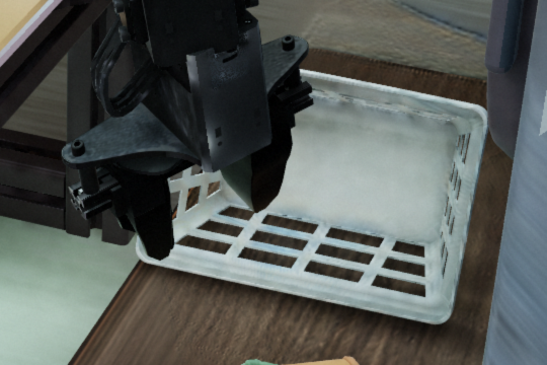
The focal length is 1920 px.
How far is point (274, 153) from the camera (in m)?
0.70
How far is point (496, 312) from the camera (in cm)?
64.2
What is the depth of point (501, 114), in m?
0.70
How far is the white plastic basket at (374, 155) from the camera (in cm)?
87.0
